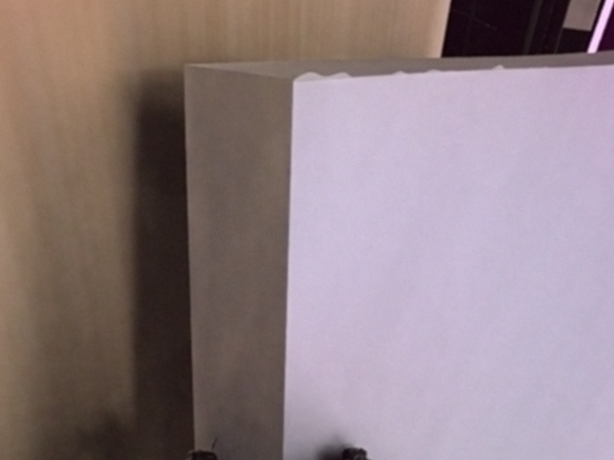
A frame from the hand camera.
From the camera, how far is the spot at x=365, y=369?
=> Approx. 8.9cm.
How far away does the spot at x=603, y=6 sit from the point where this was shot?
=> Approx. 156.3cm.
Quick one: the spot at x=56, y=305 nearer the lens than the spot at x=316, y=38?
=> Yes.
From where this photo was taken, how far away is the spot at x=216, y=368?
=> Approx. 8.8cm.
